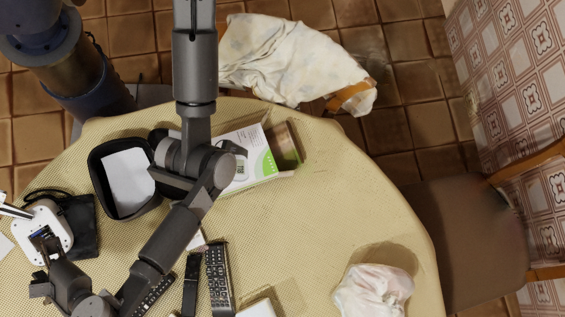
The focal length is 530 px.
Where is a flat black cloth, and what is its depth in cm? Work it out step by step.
Position in the image: (77, 208)
Endpoints: (76, 195), (84, 259)
Apparent size = √((84 − 76)² + (259 − 195)²) = 64 px
Physical size ≈ 15.2 cm
Distance = focal length × physical size ÷ apparent size = 530 × 15.2 ÷ 64 = 125.9 cm
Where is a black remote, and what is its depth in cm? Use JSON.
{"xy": [213, 255], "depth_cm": 123.9}
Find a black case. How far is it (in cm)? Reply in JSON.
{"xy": [99, 181], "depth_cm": 128.7}
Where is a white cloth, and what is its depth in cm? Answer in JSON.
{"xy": [273, 69], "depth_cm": 136.9}
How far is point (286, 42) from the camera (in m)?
1.306
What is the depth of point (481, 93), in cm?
215.7
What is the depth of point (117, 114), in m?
1.623
